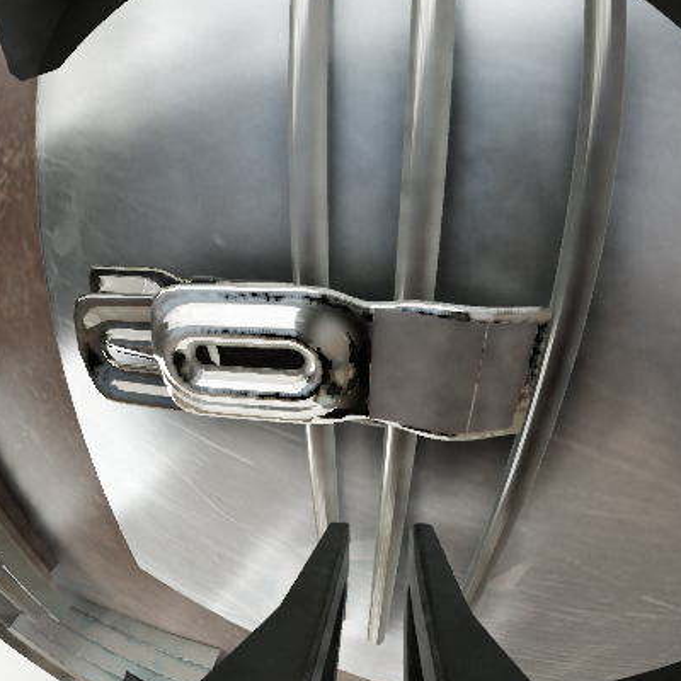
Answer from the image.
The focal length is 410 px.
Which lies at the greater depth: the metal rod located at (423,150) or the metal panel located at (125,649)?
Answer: I'd go with the metal panel.
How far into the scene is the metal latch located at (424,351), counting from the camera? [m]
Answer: It's 0.072 m away.
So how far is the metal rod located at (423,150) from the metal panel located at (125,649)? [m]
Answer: Roughly 0.610 m.
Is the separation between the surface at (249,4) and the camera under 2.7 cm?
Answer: no
